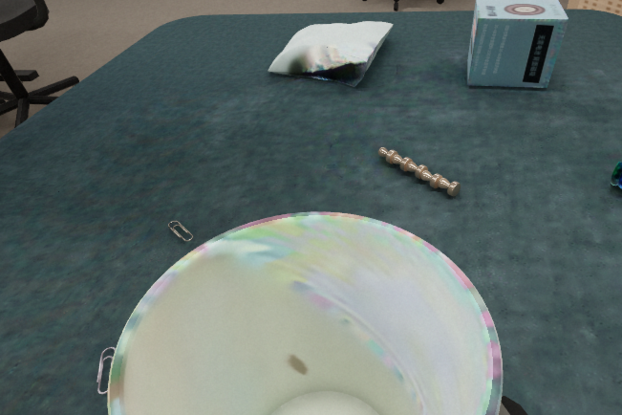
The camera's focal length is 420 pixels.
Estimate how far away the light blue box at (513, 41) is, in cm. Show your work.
Real size ≈ 9.2 cm
Endpoints: (470, 40), (560, 43)
Size in the image = √((560 - 470)² + (43 - 40)²) = 90 px
Distance = focal length × real size / size in the image = 420 × 9.2 / 90 = 42.9 cm
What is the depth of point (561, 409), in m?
0.21
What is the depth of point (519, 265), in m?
0.28
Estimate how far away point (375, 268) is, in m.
0.12
